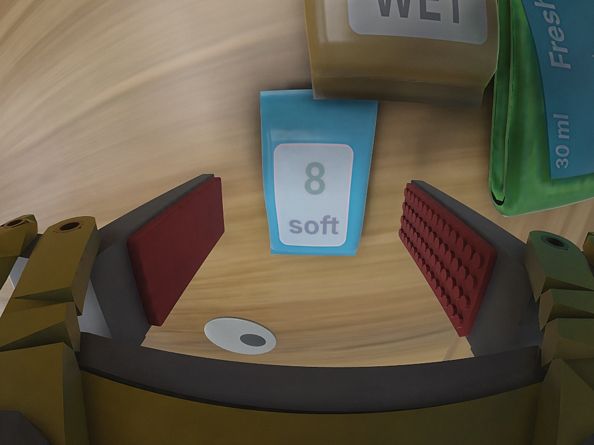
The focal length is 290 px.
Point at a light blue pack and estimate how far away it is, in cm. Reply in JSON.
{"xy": [310, 187], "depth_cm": 12.8}
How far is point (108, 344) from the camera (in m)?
0.024
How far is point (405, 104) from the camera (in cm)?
12.0
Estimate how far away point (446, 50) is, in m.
0.077
